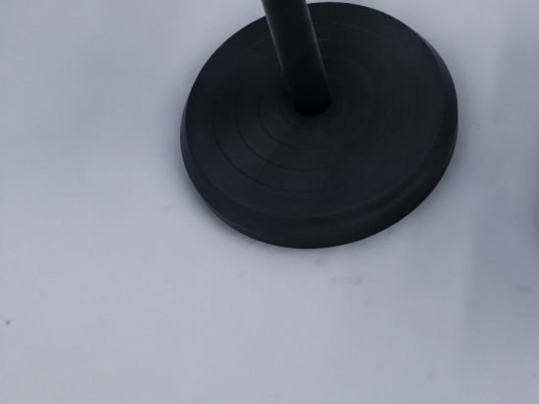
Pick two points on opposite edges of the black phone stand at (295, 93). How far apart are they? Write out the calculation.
Physical size ≈ 11.2 cm
Edges: (203, 66), (456, 142)
Apparent size = √((456 - 203)² + (142 - 66)²) = 264 px
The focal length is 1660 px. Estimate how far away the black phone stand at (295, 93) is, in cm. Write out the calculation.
Distance from the camera = focal length × physical size / apparent size = 1660 × 11.2 / 264 = 70.4 cm
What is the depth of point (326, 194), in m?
0.648
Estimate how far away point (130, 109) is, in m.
0.710
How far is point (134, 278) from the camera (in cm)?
66.3
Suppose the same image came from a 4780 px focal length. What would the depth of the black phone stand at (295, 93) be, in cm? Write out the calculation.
Distance from the camera = focal length × physical size / apparent size = 4780 × 11.2 / 264 = 202.8 cm
